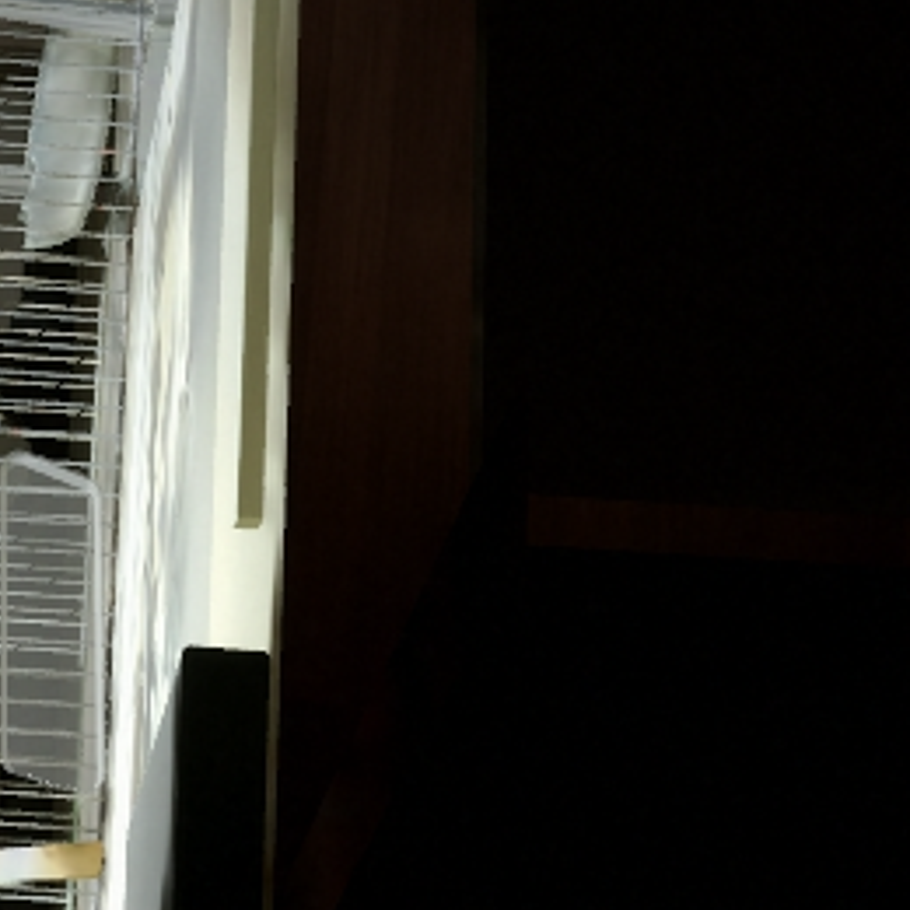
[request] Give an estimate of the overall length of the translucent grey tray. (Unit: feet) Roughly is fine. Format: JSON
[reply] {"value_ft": 1}
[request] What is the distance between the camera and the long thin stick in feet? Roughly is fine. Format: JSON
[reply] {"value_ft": 11}
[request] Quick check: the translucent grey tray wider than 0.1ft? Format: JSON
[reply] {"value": true}
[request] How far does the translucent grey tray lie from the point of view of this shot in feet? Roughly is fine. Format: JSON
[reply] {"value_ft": 11}
